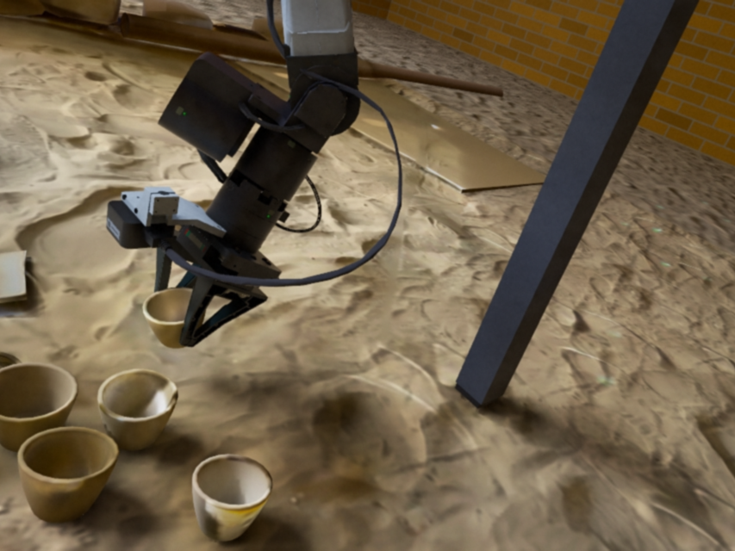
Query: Can you tell me whether pixel 31,466 or pixel 570,130 is closer to the camera? Answer in JSON.
Result: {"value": "pixel 31,466"}
Query: Can you tell me whether pixel 242,202 or pixel 54,469 is closer to the camera? Answer in JSON.
Result: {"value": "pixel 54,469"}
Query: Estimate how far from the lens the clay cup located at 51,390 is. I need it in mm. Answer in JSON.
Result: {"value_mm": 477}
Query: how about pixel 220,466, is it farther than 890mm from the camera
Answer in JSON.
Result: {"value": false}
